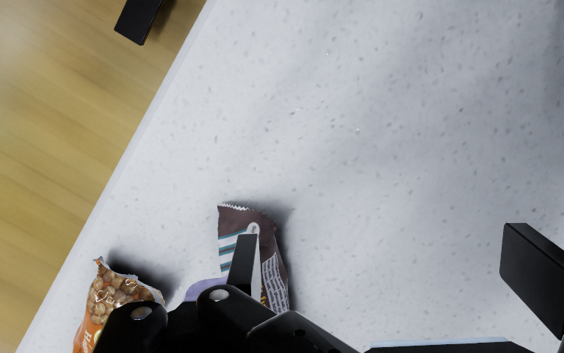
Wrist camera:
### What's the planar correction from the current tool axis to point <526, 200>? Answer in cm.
right: 10.7, down: 1.6

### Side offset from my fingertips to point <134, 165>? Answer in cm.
left: 12.0

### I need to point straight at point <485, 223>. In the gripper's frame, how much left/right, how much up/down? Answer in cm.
right: 8.5, down: 3.0

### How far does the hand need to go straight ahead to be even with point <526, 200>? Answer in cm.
8.5

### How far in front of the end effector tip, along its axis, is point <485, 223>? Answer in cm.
8.5

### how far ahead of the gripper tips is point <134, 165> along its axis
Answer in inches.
3.5

